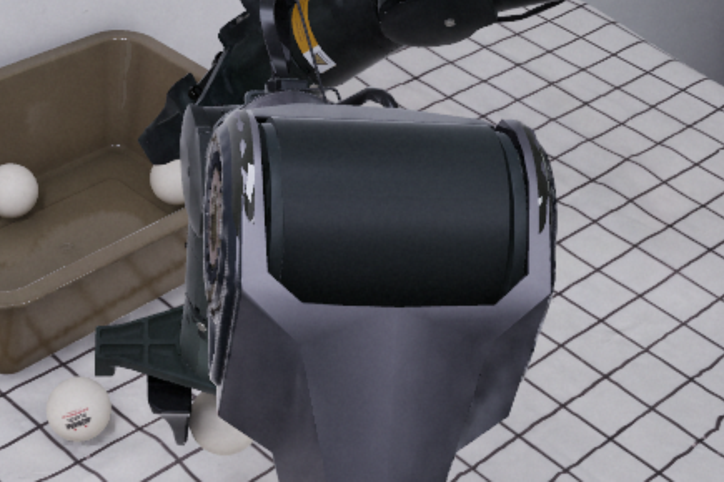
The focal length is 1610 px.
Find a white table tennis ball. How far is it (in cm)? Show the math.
Location: (65, 409)
Endpoints: (46, 409), (111, 409)
Apparent size = 111 - 46 = 65 px
Physical size ≈ 4.0 cm
Distance from the camera = focal length × physical size / apparent size = 1610 × 4.0 / 65 = 99.1 cm
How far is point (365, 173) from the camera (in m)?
0.450
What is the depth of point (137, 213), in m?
1.213
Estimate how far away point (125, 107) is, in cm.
127.5
